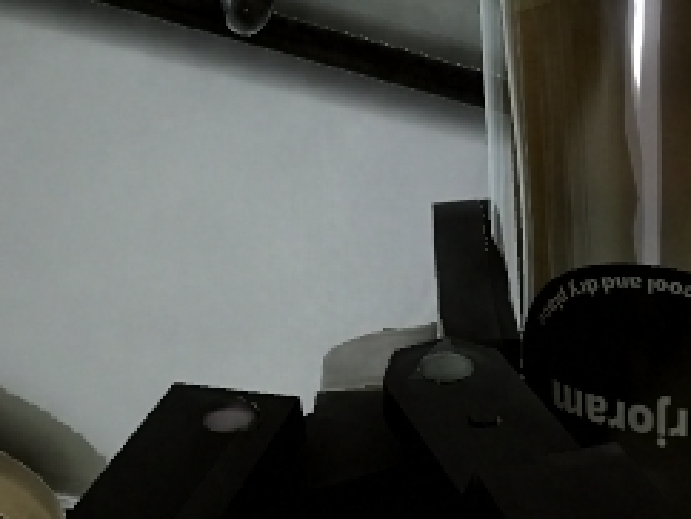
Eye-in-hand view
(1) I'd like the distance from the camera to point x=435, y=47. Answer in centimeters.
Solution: Approximately 27.1 cm
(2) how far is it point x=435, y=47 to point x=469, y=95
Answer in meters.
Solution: Approximately 0.014 m
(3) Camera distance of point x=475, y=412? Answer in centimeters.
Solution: Approximately 11.7 cm
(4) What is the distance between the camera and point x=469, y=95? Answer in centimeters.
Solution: Approximately 26.4 cm
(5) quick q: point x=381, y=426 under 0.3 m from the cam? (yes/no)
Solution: Yes
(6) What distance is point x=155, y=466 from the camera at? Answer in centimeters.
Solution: Approximately 11.3 cm
